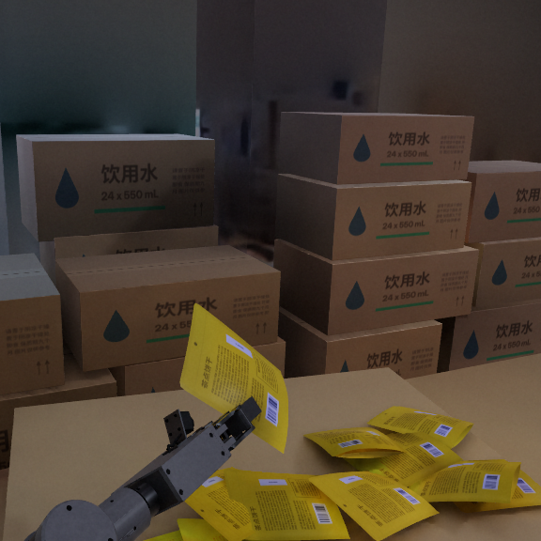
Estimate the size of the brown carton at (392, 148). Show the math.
True size: about 59.7 cm
Opposite edges: (279, 147), (470, 150)
Size in pixels = sqrt((470 - 279)^2 + (150 - 147)^2) = 191 px
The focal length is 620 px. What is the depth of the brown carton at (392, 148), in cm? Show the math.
Depth = focal length * true size / size in pixels = 620 * 59.7 / 191 = 193.8 cm
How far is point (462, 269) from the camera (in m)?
2.038
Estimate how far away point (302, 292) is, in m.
1.994
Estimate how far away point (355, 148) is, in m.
1.771
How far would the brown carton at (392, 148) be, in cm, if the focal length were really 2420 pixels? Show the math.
Depth = focal length * true size / size in pixels = 2420 * 59.7 / 191 = 756.4 cm
